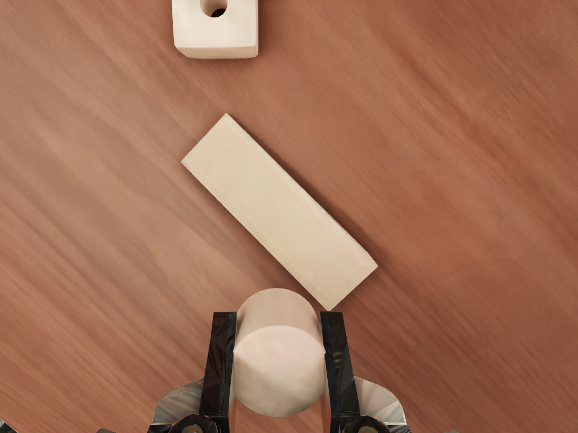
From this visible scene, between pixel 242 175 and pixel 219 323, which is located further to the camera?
pixel 242 175

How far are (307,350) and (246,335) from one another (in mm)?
18

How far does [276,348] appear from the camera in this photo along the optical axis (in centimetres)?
12.5

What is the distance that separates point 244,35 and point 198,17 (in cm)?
1.7

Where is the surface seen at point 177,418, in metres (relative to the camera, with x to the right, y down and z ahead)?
(-0.028, 0.050, 0.111)

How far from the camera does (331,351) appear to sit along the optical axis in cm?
12.7

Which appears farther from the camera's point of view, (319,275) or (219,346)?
(319,275)

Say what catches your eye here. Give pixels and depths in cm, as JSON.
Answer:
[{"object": "long wooden block", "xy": [275, 205], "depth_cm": 19.0}, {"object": "short wooden cylinder", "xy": [290, 385], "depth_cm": 12.8}]

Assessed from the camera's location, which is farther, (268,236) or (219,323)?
(268,236)

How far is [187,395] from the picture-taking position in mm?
116

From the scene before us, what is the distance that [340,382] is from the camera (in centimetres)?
11.8

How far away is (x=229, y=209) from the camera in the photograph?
0.192m

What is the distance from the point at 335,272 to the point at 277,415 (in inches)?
2.87

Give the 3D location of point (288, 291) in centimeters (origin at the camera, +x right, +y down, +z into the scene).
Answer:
(0.0, 2.5, 15.0)

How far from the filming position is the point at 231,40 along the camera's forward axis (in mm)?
160

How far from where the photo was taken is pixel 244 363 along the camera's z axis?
12.6cm

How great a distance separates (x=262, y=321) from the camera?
0.419 feet

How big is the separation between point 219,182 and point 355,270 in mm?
68
